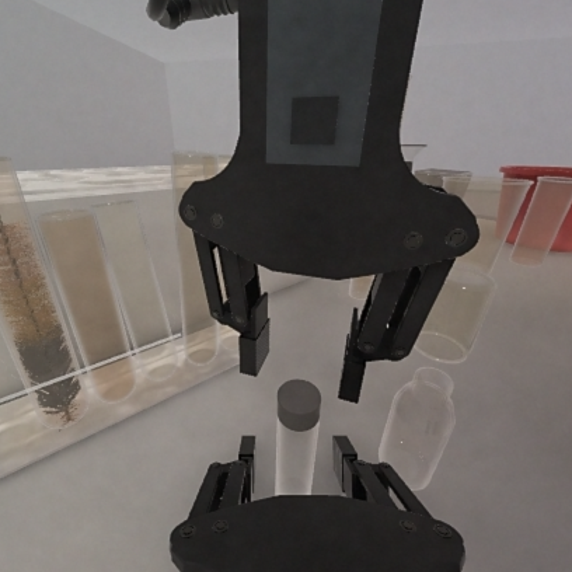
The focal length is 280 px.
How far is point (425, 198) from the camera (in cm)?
7.3
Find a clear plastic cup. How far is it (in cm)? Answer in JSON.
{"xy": [539, 216], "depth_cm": 45.3}
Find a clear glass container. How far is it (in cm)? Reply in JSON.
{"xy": [428, 415], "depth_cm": 14.8}
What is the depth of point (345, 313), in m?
0.35
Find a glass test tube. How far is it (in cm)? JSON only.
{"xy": [83, 241], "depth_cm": 16.5}
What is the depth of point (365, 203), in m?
0.08
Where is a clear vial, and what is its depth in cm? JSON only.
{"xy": [297, 466], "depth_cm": 13.7}
